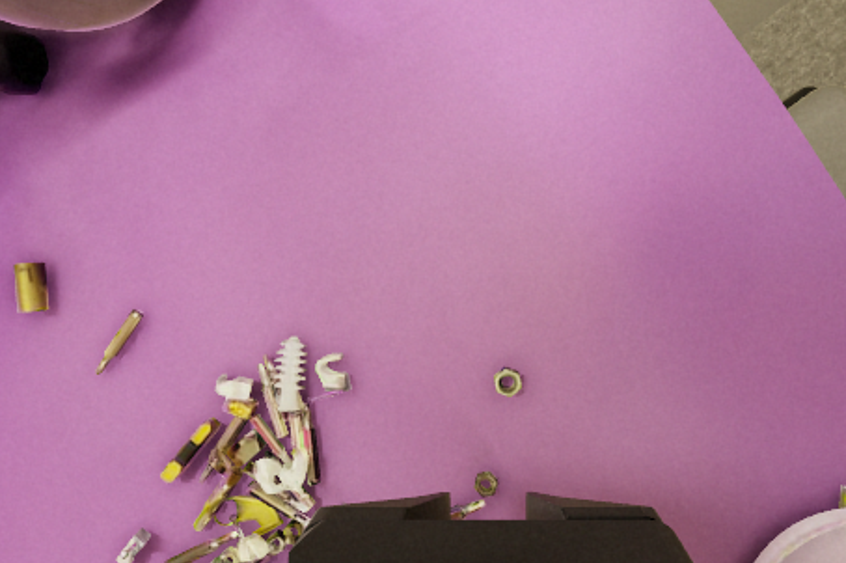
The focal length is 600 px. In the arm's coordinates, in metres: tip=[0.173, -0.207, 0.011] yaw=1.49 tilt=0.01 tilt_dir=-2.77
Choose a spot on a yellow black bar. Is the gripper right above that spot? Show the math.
Yellow black bar: at (181, 457)
Going straight down, the gripper lands at: (489, 454)
Error right in the picture ≈ -0.119 m
Error up in the picture ≈ 0.001 m
Picture right, in the arm's axes = (cos(yaw), sin(yaw)) = (cos(1.49), sin(1.49)) = (0.081, 0.997)
Picture up, in the arm's axes = (-sin(yaw), cos(yaw)) = (-0.997, 0.081)
Move = error right × picture right + error up × picture up = -0.119 × (0.081, 0.997) + 0.001 × (-0.997, 0.081) = (-0.011, -0.119) m
New position = tip + move = (0.173, -0.207) + (-0.011, -0.119) = (0.162, -0.326) m
Distance to move = √((-0.011)² + (-0.119)²) = 0.120 m
Lined up (within 0.02 m)? 0.120 ≥ 0.02, so no
